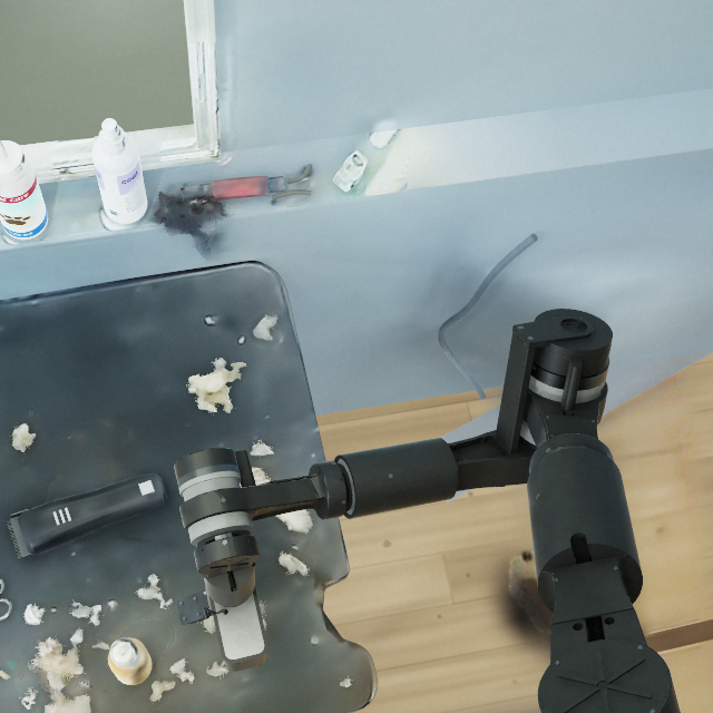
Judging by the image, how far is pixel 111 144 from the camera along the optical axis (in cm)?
133.4

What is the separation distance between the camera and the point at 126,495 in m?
1.468

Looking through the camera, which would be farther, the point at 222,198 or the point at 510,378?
the point at 222,198

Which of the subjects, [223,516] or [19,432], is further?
[19,432]

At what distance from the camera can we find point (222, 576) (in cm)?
118.1

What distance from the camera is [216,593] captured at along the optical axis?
1.205 meters

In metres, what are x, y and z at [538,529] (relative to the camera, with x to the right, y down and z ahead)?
(0.147, 0.140, 1.059)

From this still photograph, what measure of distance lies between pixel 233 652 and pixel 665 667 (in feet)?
1.620

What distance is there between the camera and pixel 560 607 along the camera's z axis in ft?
3.219

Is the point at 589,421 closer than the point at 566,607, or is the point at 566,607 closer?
the point at 566,607

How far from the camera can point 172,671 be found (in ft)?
4.708

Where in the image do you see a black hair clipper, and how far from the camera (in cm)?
[36,523], 145.4 cm

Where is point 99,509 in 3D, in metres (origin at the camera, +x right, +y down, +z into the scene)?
(-0.286, 0.171, 1.459)

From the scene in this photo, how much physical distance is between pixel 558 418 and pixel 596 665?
30.5 centimetres

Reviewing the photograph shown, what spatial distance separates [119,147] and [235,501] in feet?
1.369

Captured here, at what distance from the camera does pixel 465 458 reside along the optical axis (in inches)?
49.02

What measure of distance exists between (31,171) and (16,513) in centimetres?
38.4

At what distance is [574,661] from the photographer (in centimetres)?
93.4
